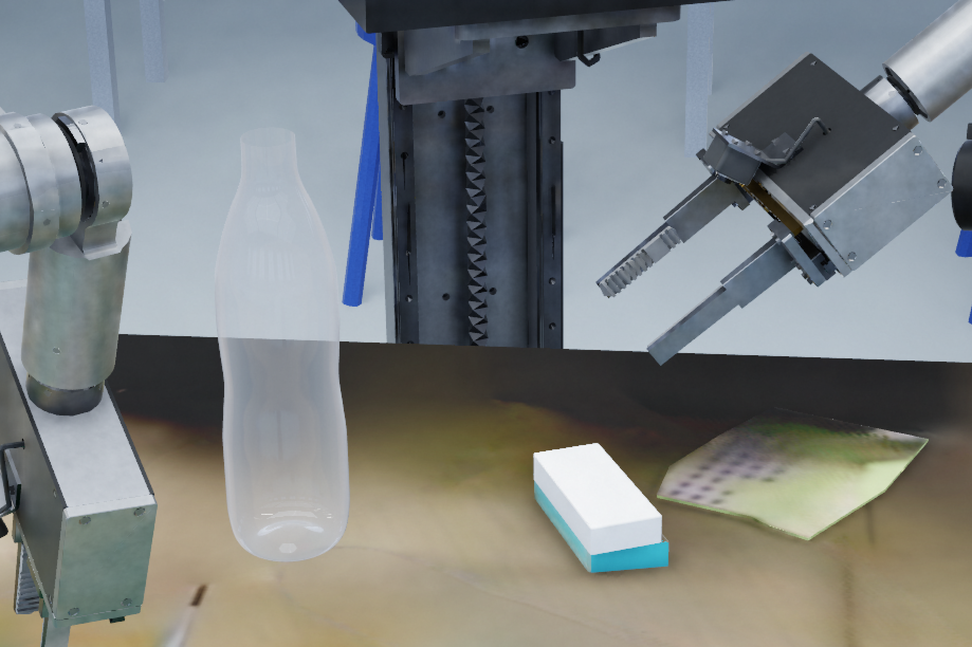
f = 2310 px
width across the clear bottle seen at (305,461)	7 cm
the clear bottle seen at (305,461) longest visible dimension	26 cm
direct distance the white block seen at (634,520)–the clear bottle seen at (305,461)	20 cm
